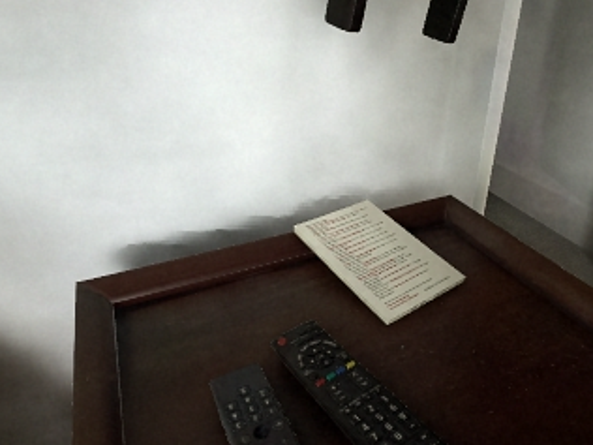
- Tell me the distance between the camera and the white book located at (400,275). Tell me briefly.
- Approximately 20.6in.
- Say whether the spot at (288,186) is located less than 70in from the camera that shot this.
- yes
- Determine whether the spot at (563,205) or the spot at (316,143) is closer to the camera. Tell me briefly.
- Closer: the spot at (316,143)
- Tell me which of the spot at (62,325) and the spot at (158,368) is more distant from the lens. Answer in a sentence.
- The spot at (62,325) lies farther out.
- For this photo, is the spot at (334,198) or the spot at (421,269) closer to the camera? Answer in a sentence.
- That would be the spot at (421,269).
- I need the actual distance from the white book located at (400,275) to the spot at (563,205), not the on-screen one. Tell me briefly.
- Straight line: 60.3in.
